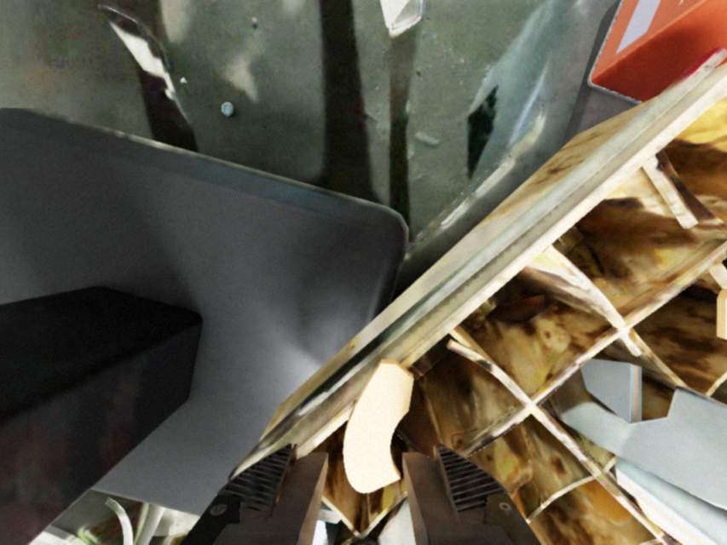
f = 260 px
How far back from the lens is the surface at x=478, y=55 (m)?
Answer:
0.548 m or so.
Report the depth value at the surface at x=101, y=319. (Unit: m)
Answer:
0.300 m.
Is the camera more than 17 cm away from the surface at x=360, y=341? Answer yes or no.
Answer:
Yes.
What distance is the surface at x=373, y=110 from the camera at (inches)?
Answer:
It's about 22.5 in away.
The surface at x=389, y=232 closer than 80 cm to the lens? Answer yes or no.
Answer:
Yes.
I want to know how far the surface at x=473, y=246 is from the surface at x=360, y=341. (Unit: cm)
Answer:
I get 13.5 cm.
